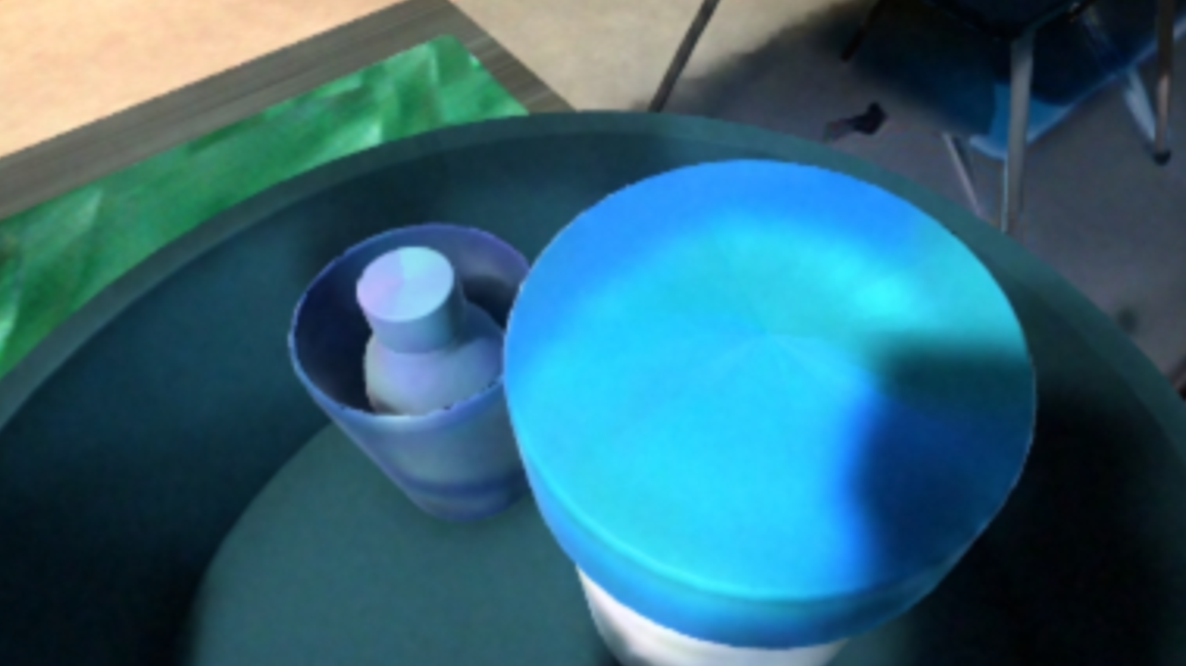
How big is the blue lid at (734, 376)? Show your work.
Real span ~ 8.2 cm
Edges: (560, 231), (957, 561)
Apparent span = sqrt((957 - 560)**2 + (561 - 231)**2) = 516 px
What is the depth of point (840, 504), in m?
0.11
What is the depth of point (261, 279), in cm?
20.8
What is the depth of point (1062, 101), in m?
1.33
